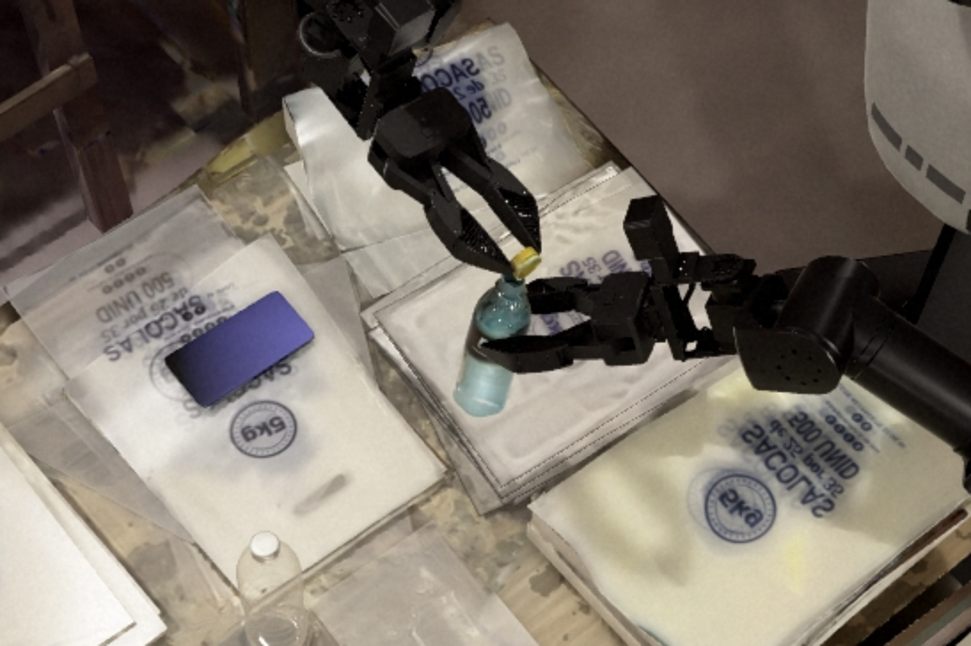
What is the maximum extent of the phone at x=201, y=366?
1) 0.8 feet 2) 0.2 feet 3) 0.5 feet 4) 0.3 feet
3

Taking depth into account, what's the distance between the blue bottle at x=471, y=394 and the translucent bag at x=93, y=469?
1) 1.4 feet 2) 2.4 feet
1

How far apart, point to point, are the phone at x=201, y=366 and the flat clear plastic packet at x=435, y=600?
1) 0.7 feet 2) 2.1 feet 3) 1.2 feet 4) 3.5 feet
3

